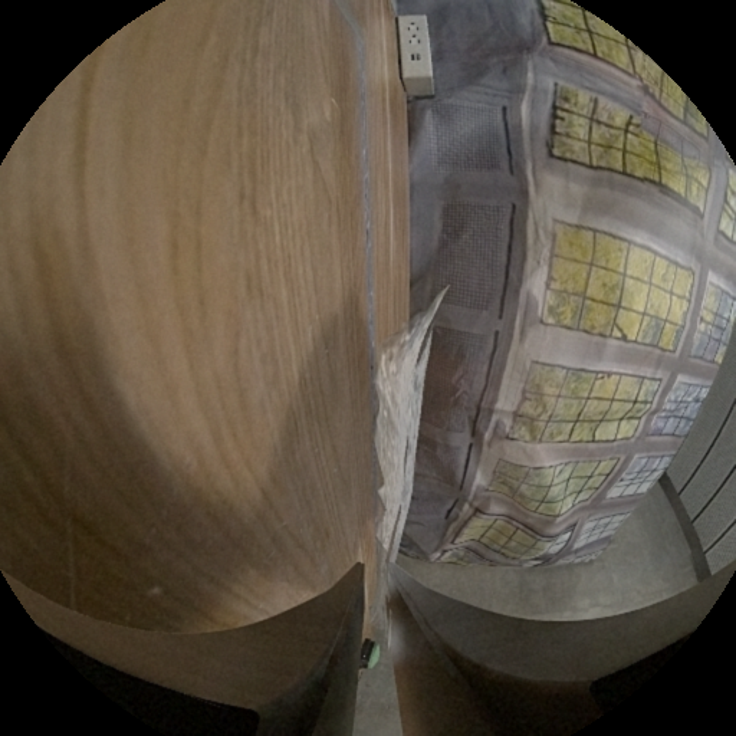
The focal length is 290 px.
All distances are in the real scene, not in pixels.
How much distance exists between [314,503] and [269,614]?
2.70 inches

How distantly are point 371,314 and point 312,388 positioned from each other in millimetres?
118

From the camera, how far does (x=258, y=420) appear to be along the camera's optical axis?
9.5 centimetres

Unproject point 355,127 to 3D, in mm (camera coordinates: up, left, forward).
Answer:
(160, 8, 146)

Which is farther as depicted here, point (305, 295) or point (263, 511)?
point (305, 295)

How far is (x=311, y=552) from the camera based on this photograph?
14.8 centimetres

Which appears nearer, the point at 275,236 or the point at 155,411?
the point at 155,411

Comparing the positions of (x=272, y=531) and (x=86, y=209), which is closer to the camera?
(x=86, y=209)

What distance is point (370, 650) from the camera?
426 millimetres

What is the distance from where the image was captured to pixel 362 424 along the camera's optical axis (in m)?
0.245

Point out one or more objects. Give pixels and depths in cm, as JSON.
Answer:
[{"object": "white box", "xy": [408, 45], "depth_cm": 22.4}, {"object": "whitish sheet", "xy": [394, 355], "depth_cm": 13.2}]

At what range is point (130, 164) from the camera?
0.033 metres

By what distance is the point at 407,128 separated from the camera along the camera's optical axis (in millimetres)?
348

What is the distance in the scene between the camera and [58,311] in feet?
0.091

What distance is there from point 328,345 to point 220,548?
110 mm

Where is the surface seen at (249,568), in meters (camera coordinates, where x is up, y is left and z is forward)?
(-0.078, 0.046, 0.087)

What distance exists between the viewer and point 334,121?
0.380ft

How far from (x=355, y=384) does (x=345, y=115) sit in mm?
185
